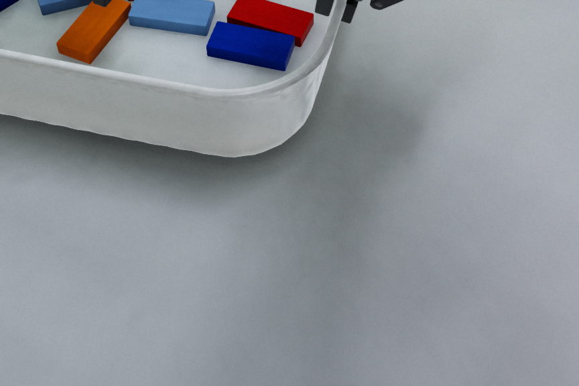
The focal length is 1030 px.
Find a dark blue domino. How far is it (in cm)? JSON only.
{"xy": [243, 49], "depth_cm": 52.9}
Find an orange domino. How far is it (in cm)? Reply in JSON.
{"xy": [106, 21], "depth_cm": 53.8}
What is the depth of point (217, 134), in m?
0.47
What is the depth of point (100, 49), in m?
0.53
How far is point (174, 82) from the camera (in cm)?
44.5
